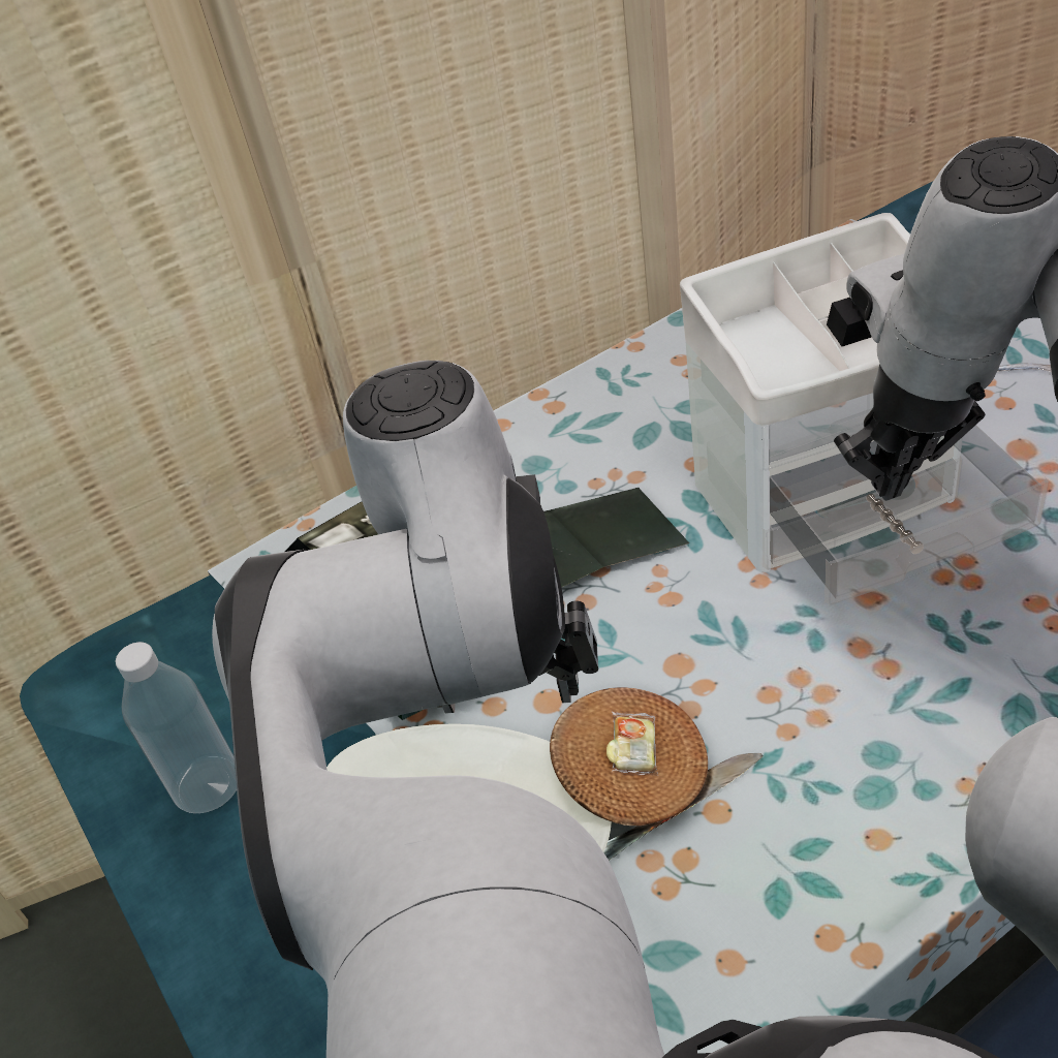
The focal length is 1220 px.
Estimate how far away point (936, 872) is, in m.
0.935
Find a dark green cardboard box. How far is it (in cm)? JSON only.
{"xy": [582, 539], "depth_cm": 123.7}
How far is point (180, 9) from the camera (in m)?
1.122
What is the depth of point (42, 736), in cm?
116.7
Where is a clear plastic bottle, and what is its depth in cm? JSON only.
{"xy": [159, 727], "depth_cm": 98.7}
